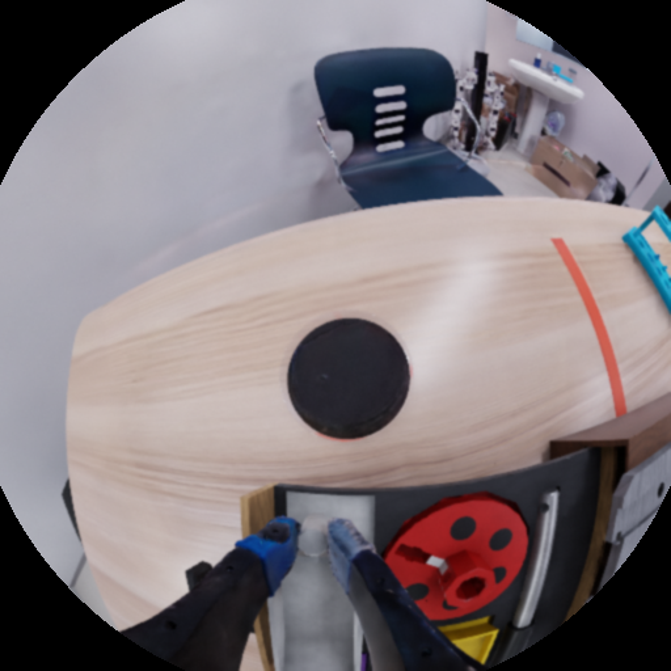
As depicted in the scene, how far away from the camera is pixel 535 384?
142 millimetres

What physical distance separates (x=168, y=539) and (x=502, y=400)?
30.3 centimetres

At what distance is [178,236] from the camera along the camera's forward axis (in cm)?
57.6

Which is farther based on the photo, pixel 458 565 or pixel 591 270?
pixel 591 270

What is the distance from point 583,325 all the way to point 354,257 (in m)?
0.217

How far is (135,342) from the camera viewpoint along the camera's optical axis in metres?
0.218

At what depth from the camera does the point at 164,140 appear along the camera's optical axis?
1.202 ft

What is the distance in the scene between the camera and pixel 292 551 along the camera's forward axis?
67 mm

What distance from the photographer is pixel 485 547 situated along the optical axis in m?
0.075

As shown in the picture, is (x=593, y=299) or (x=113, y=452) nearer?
(x=593, y=299)

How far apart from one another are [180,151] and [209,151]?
0.269ft

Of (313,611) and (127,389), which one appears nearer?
(313,611)

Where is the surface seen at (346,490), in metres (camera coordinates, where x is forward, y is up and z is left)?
(0.103, -0.072, -0.005)

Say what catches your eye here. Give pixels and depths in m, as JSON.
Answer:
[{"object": "shaft", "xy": [545, 530], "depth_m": 0.067}, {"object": "flywheel", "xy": [459, 568], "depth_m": 0.064}, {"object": "petri dish", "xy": [321, 366], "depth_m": 0.173}]

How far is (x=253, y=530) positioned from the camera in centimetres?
8.0

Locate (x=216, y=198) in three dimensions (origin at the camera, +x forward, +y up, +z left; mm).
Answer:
(595, 391, 338)

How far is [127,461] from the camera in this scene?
173 millimetres

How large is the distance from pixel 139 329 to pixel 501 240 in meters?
0.379
